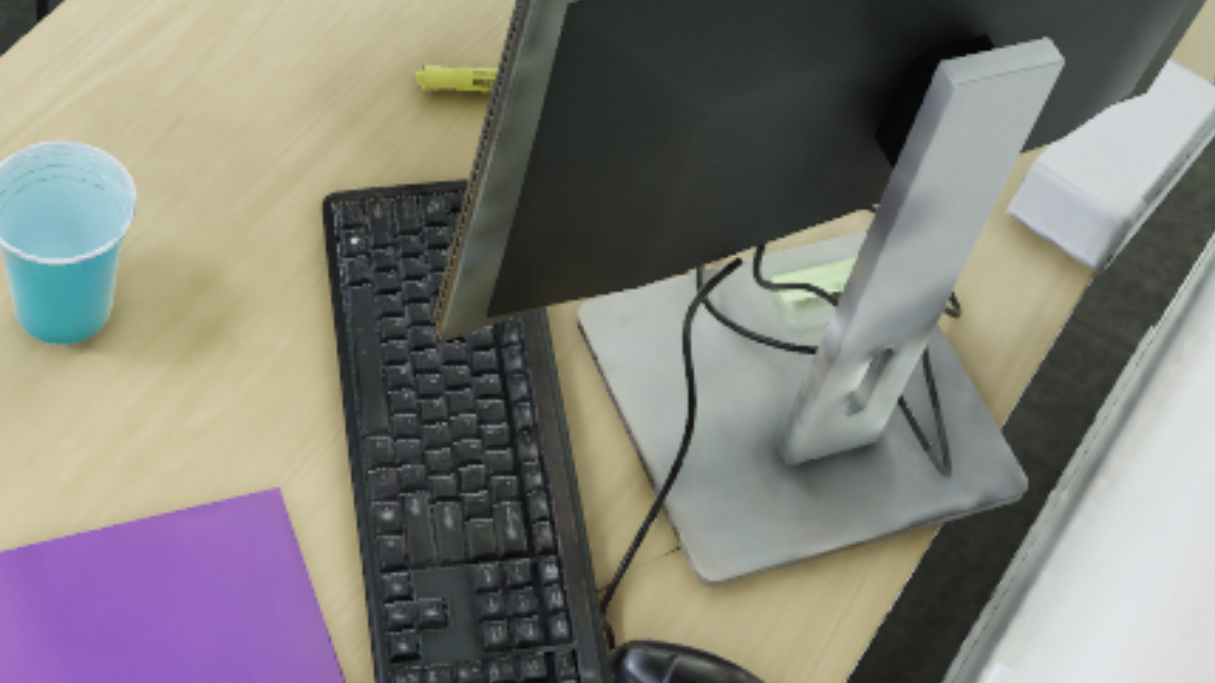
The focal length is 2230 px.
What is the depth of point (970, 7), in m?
1.206
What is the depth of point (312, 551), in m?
1.392
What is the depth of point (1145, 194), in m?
1.576
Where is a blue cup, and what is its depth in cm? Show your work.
Location: (52, 191)
Endpoints: (26, 331), (74, 141)
Size in pixels = sqrt((74 - 26)**2 + (331 - 141)**2) = 196 px
True size ~ 13.2 cm
Depth = focal length * true size / size in pixels = 2230 * 13.2 / 196 = 150.2 cm
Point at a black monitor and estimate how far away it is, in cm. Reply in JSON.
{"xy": [635, 140], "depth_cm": 116.8}
